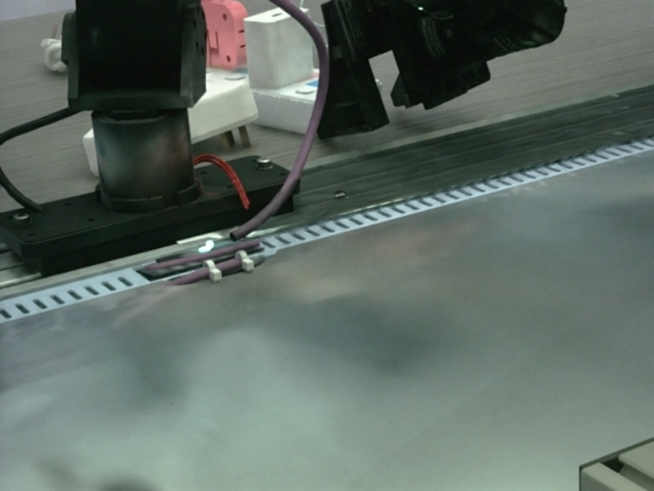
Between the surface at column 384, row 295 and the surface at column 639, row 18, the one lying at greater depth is the surface at column 639, row 18.
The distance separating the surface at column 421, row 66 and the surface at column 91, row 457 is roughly 501 mm.
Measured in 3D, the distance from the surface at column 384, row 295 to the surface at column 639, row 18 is 742 mm.
